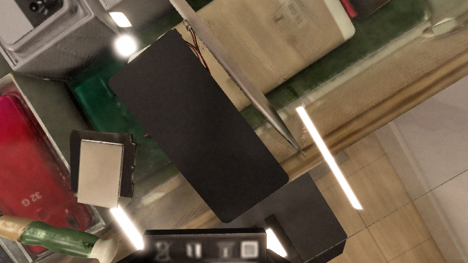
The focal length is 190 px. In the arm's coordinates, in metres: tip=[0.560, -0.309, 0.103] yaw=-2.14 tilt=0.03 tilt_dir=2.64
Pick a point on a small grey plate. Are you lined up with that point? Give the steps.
Small grey plate: at (93, 164)
Where the gripper would land: (207, 210)
Gap right in the image ≈ -0.075 m
Gap up in the image ≈ 0.034 m
Image right, in the arm's axes = (cos(yaw), sin(yaw)) = (cos(-2.14), sin(-2.14)) = (-0.539, -0.842)
Image up, in the arm's axes = (-sin(yaw), cos(yaw)) = (0.842, -0.539)
Move = gap right × image right + gap up × image up = -0.075 × (-0.539, -0.842) + 0.034 × (0.842, -0.539) = (0.069, 0.045) m
Target = tip + move = (0.560, -0.309) + (0.069, 0.045) = (0.629, -0.264) m
Length of the move = √(0.069² + 0.045²) = 0.082 m
Lined up (within 0.02 m)? 0.082 ≥ 0.02, so no
